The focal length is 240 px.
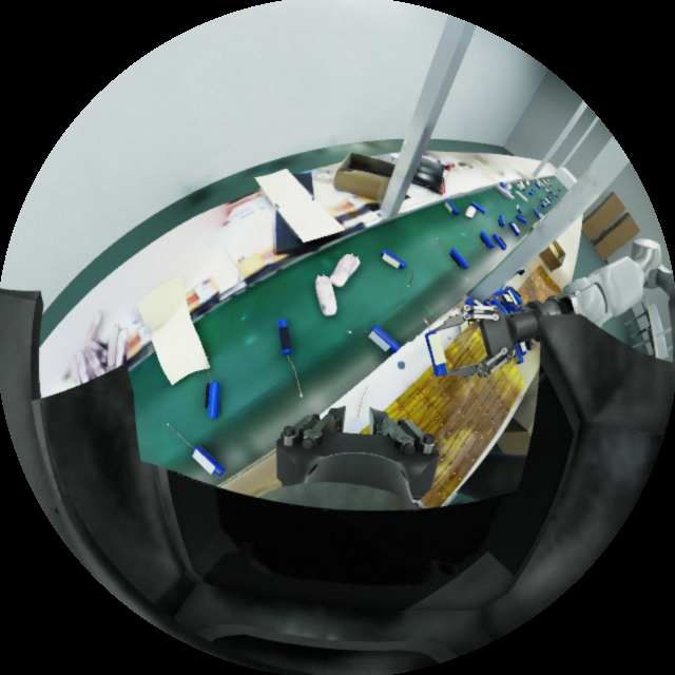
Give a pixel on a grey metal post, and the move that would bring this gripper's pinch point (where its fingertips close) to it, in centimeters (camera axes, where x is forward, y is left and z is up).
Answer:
[537,243], offset (6.9, -35.2, 24.9)

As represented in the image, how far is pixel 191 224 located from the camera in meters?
0.50

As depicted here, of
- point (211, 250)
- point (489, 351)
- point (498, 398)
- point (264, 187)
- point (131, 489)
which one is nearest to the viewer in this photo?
point (131, 489)

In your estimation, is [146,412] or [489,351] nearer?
[489,351]

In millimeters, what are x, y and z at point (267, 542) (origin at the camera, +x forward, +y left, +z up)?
(14, 6, -17)

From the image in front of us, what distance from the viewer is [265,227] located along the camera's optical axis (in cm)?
51.7

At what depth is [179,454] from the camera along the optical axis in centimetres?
34.1

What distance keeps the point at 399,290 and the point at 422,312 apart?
0.242 ft

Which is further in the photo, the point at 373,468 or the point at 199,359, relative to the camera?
the point at 199,359

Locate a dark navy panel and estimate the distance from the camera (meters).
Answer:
(292, 238), 0.497 meters

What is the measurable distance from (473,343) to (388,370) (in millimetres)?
205

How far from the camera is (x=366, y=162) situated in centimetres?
64.4

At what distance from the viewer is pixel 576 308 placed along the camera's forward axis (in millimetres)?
204

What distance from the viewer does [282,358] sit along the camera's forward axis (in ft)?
1.43

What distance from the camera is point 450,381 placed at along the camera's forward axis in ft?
1.41

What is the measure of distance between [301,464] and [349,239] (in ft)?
1.81

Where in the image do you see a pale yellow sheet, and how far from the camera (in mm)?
[170,339], 391 mm

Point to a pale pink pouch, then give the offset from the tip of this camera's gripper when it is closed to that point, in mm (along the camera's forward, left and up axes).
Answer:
(322, 282), offset (249, 52, 189)

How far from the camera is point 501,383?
17.47 inches

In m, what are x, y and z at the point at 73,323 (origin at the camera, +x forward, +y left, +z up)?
(0.355, 0.738, 0.040)

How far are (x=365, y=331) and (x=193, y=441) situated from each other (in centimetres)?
40.4

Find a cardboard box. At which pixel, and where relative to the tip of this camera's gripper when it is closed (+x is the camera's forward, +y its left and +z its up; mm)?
(370, 180), offset (328, -73, 516)
